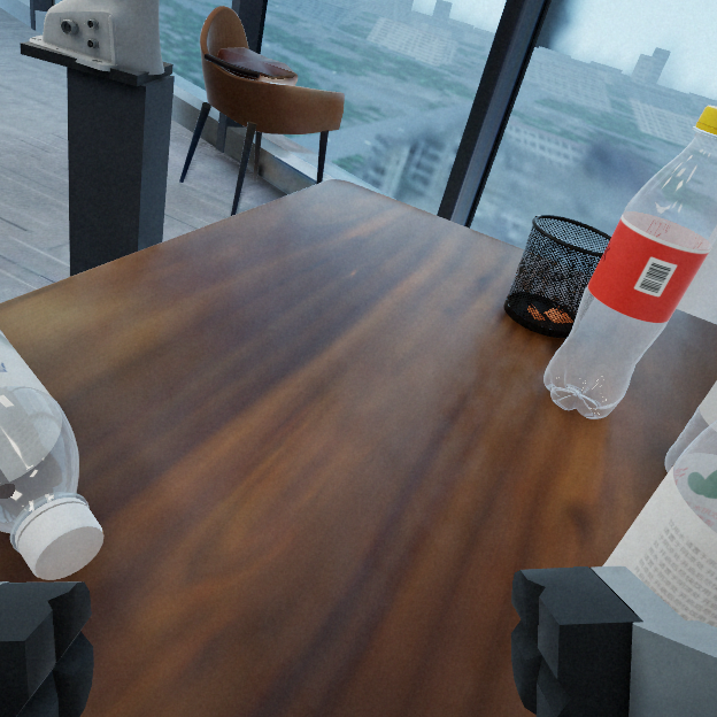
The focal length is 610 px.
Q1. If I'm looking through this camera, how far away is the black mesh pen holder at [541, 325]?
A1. Relative to the camera, the black mesh pen holder at [541, 325] sits at a depth of 63.5 centimetres.

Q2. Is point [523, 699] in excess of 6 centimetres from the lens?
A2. Yes

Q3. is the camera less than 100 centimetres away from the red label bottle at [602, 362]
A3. Yes

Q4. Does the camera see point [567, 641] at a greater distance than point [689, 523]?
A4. No

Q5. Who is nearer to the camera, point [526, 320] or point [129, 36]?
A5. Of point [129, 36] and point [526, 320], the one nearer the lens is point [526, 320].

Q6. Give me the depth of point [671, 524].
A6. Point [671, 524] lies at roughly 24.3 centimetres from the camera.

